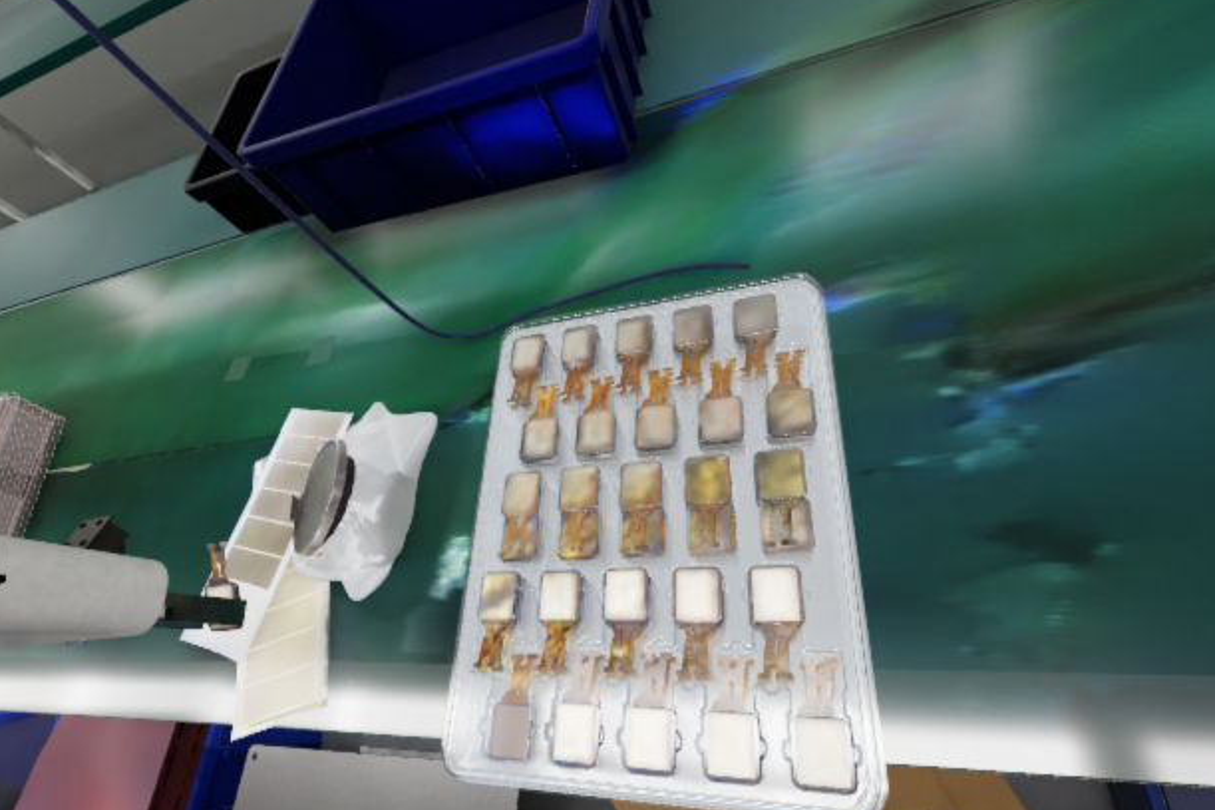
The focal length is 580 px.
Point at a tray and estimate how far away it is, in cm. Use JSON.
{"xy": [728, 377], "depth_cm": 46.2}
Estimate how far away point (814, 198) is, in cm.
58.1
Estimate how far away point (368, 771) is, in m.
0.99
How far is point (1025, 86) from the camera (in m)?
0.55
